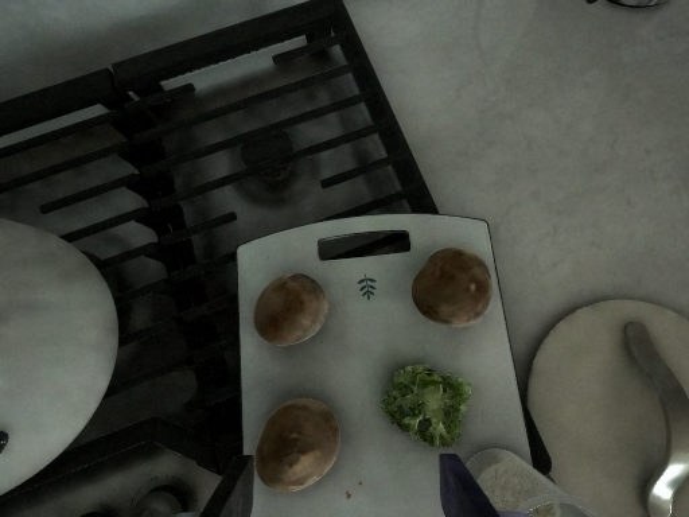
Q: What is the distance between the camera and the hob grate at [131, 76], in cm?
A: 27.9 centimeters
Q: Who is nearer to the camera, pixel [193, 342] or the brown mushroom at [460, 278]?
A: The brown mushroom at [460, 278]
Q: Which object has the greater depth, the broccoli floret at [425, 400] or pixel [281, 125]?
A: Pixel [281, 125]
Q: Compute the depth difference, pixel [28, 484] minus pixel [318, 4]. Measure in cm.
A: -7.3 centimeters
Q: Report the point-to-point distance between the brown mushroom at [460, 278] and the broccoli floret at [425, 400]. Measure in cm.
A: 8.4 centimeters
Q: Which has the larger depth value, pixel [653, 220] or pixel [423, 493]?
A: Pixel [653, 220]
